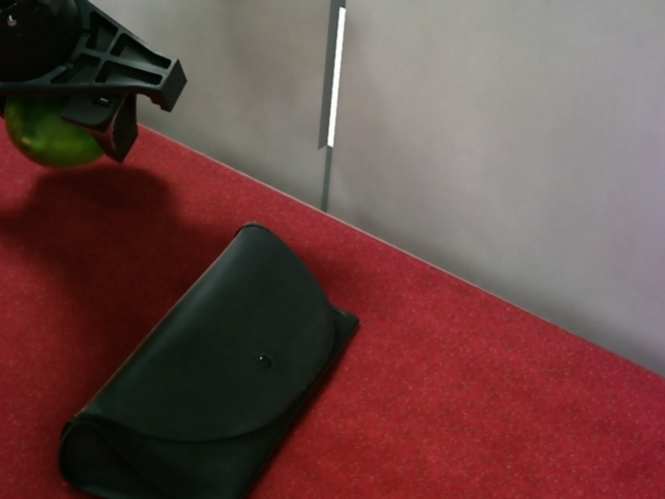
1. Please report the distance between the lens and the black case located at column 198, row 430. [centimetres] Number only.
62.1
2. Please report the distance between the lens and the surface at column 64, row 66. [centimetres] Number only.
71.8
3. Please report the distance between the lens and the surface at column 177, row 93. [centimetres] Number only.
71.9
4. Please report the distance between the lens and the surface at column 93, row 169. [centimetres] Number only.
83.4
